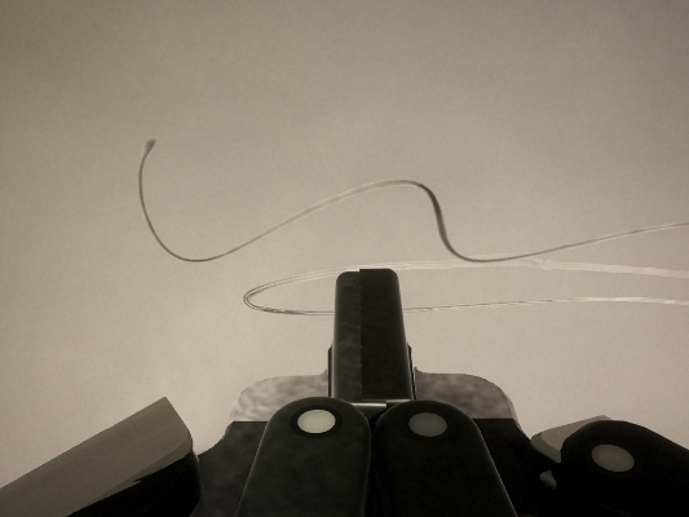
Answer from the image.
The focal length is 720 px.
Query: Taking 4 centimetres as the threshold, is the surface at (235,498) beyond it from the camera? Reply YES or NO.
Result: YES.
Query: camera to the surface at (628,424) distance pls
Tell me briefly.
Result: Looks like 7.8 centimetres.
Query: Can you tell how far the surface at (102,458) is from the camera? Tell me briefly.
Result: Roughly 7.4 centimetres from the viewpoint.
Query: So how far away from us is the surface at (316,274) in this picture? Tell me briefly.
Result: Roughly 36.1 centimetres.
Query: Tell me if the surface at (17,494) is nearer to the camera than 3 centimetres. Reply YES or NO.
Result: NO.
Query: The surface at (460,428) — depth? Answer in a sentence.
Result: The depth is 7.8 centimetres.
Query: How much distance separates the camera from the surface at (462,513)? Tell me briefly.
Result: Depth: 6.7 centimetres.
